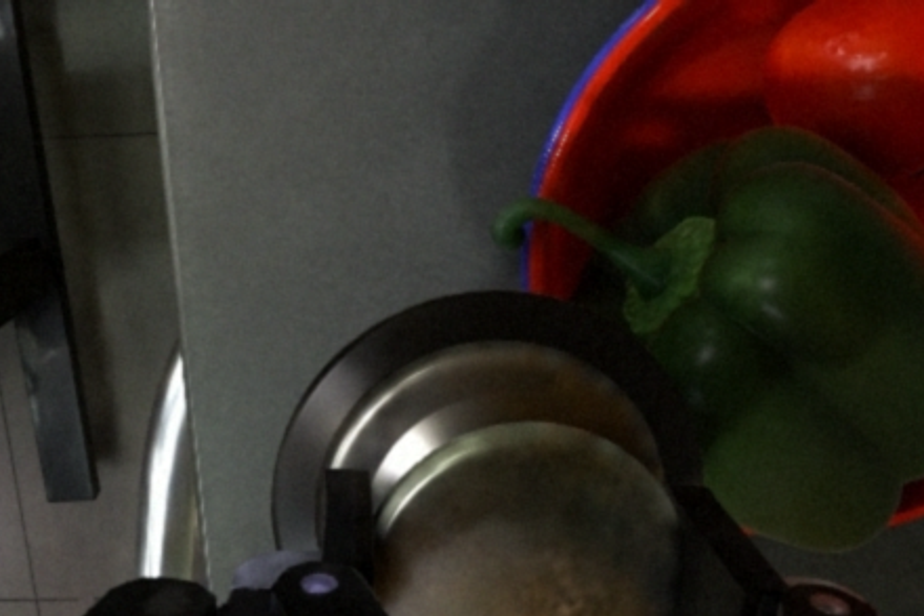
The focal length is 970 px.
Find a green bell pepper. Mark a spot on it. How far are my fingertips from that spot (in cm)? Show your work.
Where the fingertips would meet: at (507, 519), depth ≈ 17.0 cm
Green bell pepper: at (725, 276), depth ≈ 18.3 cm
Ahead = object depth − fingertip depth = 18.3 − 17.0 = 1.3 cm
Right of the fingertips ≈ 4.4 cm
Down from the fingertips ≈ -4.5 cm
Total distance = √(ahead² + right² + down²) = √(1.3² + 4.4² + (-4.5)²) = 6.4 cm
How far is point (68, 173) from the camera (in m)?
1.11
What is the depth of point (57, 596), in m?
1.31
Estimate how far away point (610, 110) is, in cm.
23.7
